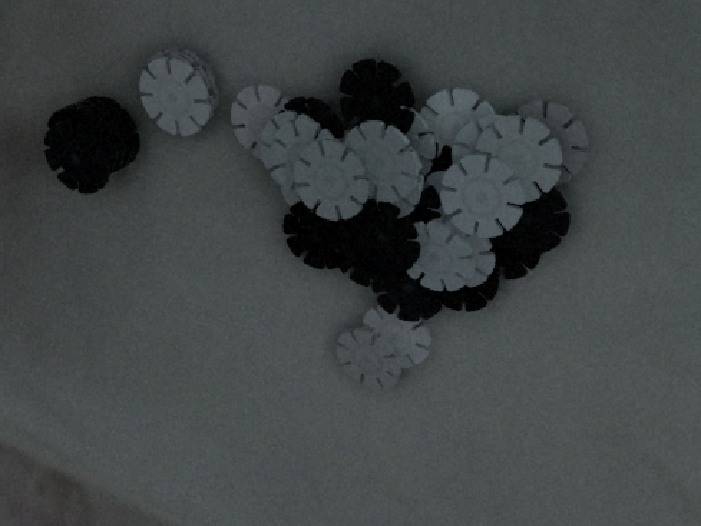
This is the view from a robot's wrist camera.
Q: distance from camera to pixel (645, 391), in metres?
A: Approximately 0.352 metres
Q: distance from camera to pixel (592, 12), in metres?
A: Approximately 0.297 metres
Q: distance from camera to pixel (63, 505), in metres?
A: Approximately 0.564 metres
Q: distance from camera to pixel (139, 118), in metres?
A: Approximately 0.403 metres
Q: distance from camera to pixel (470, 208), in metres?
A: Approximately 0.334 metres
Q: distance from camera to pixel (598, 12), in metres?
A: Approximately 0.296 metres
